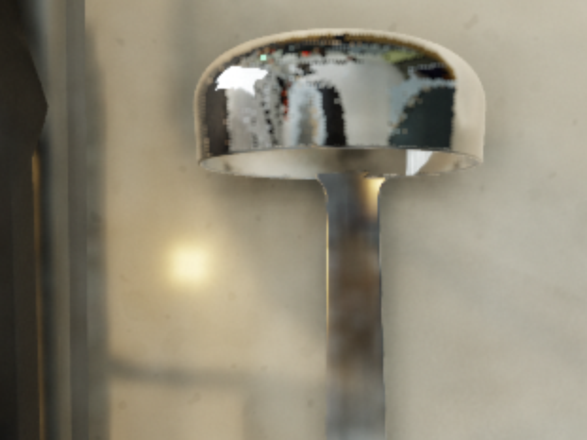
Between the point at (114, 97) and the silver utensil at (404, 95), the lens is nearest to the silver utensil at (404, 95).
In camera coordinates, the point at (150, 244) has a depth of 16 cm.
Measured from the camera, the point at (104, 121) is 16 cm away.
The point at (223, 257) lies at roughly 16 cm from the camera.
